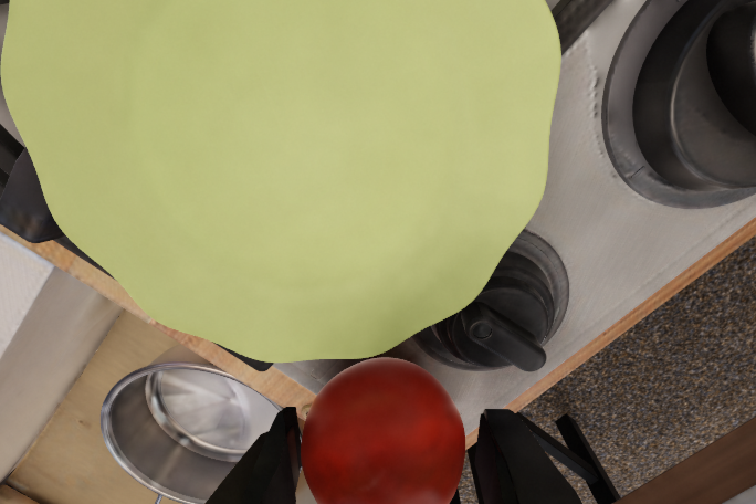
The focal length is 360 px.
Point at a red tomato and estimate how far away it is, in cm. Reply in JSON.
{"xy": [389, 460], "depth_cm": 7.9}
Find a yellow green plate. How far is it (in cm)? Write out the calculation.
Position in the image: (310, 54)
Endpoints: (5, 98), (555, 98)
Span in the image = 555 − 5 = 550 px
True span ≈ 9.7 cm
Distance = focal length × true span / span in the image = 360 × 9.7 / 550 = 6.3 cm
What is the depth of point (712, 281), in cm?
70.7
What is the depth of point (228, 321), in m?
0.082
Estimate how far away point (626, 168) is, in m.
0.092
